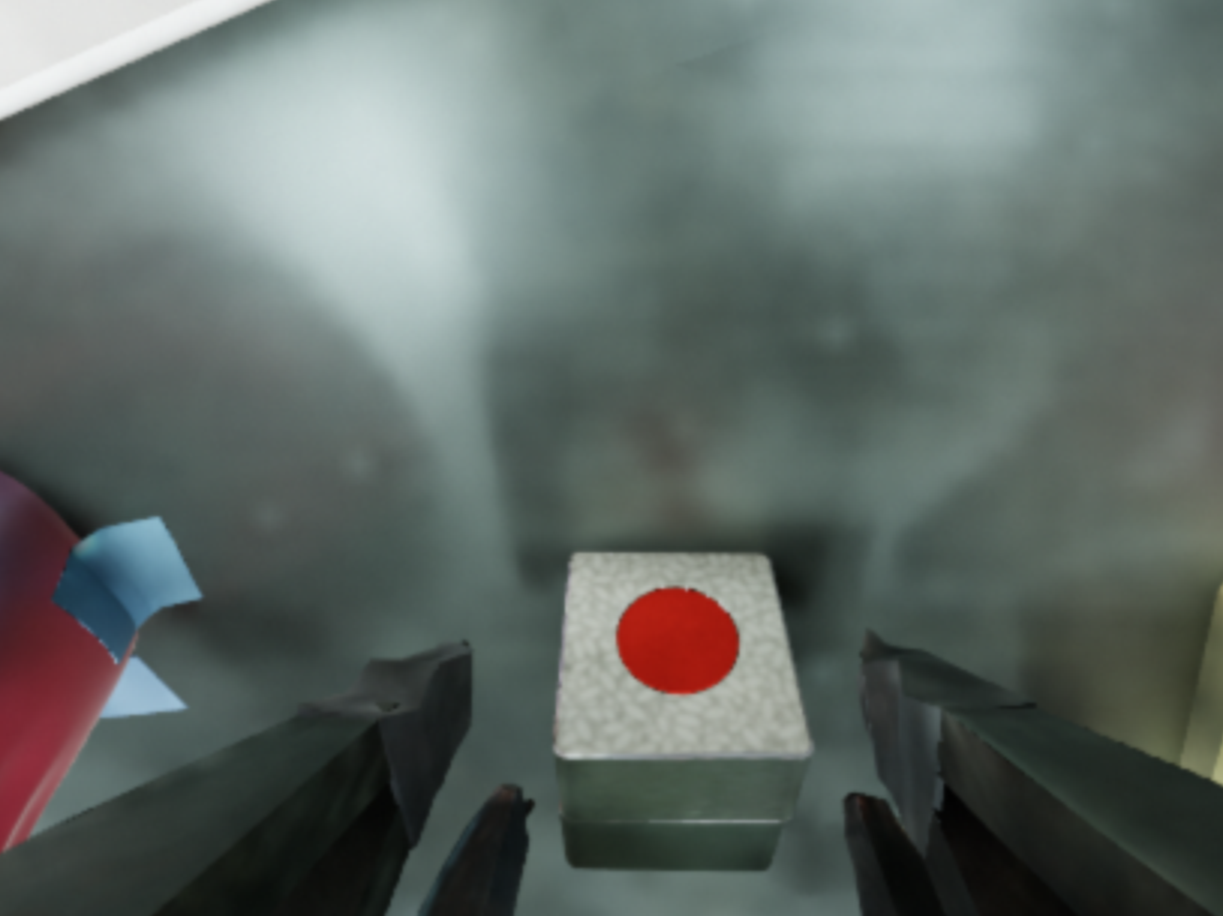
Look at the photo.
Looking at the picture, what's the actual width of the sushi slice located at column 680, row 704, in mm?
36 millimeters
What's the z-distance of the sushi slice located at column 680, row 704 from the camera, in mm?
94 millimeters
